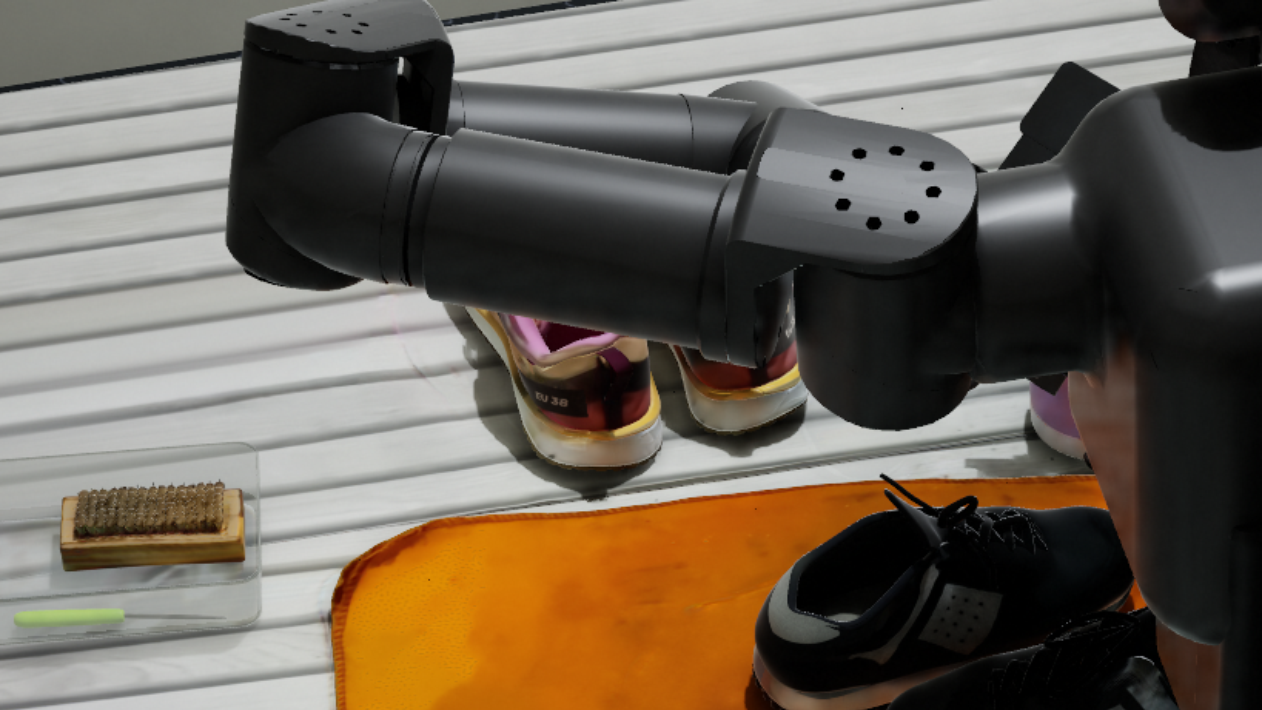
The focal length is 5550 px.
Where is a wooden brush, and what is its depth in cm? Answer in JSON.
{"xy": [113, 515], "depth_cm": 325.5}
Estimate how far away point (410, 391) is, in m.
3.373
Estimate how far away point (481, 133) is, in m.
2.672
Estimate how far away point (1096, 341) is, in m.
2.619
